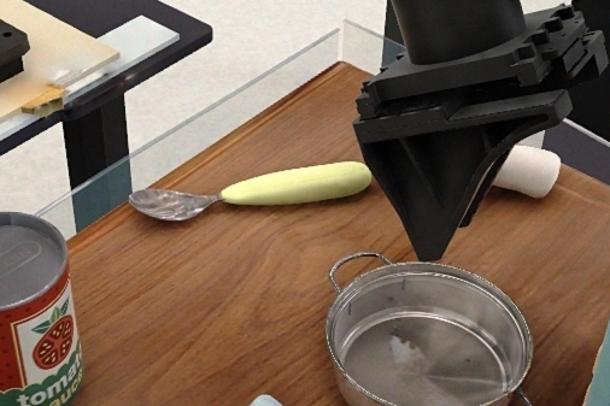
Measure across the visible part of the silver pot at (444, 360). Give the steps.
True span: about 10.0 cm
Opposite edges: (325, 343), (532, 355)
Apparent span = sqrt((532 - 325)^2 + (355 - 343)^2) = 207 px
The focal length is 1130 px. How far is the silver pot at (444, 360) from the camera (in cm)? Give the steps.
Depth = focal length * true span / apparent span = 1130 * 10.0 / 207 = 54.6 cm
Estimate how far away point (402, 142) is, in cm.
52.8
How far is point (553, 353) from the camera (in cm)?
58.6
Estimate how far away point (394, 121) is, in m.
0.52
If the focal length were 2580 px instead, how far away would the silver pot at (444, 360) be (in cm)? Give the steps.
Depth = focal length * true span / apparent span = 2580 * 10.0 / 207 = 124.6 cm
